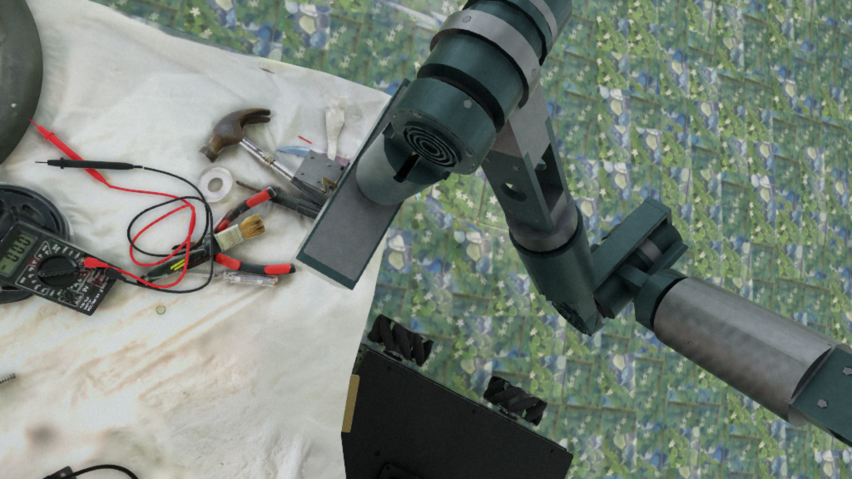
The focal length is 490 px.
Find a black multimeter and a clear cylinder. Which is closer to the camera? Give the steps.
Black multimeter: pixel (36, 266), depth ≈ 57.4 cm
Clear cylinder: pixel (272, 281), depth ≈ 68.4 cm
Compare the depths: 57.4 < 68.4
Answer: black multimeter
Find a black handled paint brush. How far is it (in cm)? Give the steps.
Position in the image: (252, 224)
Edge pixels: (213, 244), (262, 222)
Size in pixels = √((262 - 213)² + (244 - 222)²) = 54 px
Real size ≈ 7.1 cm
Distance = focal length · real size / size in pixels = 490 · 7.1 / 54 = 64.4 cm
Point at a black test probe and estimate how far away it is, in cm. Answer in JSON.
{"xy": [99, 165], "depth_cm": 63.4}
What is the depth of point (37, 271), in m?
0.58
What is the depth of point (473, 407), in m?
1.09
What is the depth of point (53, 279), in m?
0.59
